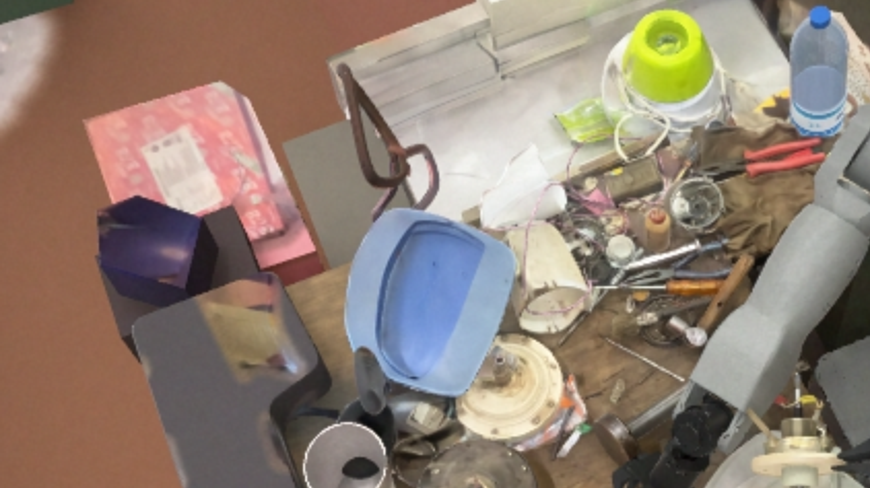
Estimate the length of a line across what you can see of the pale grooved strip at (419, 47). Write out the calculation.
Physical size ≈ 28.2 cm
Opposite edges: (334, 90), (486, 14)
Apparent size = √((486 - 334)² + (90 - 14)²) = 170 px
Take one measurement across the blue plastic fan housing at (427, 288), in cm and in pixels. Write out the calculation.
Physical size ≈ 26.1 cm
Opposite edges: (396, 382), (451, 219)
Apparent size = √((451 - 396)² + (382 - 219)²) = 172 px
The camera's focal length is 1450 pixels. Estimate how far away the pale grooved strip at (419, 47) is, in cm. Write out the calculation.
Distance = focal length · physical size / apparent size = 1450 · 28.2 / 170 = 240.5 cm
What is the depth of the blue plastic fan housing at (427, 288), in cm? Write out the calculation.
Distance = focal length · physical size / apparent size = 1450 · 26.1 / 172 = 220.0 cm
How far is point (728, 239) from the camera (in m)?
2.238
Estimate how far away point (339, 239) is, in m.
3.355
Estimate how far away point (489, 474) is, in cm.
206.1
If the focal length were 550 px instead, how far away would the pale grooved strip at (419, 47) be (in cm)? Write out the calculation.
Distance = focal length · physical size / apparent size = 550 · 28.2 / 170 = 91.2 cm
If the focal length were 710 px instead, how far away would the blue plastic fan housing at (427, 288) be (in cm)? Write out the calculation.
Distance = focal length · physical size / apparent size = 710 · 26.1 / 172 = 107.7 cm
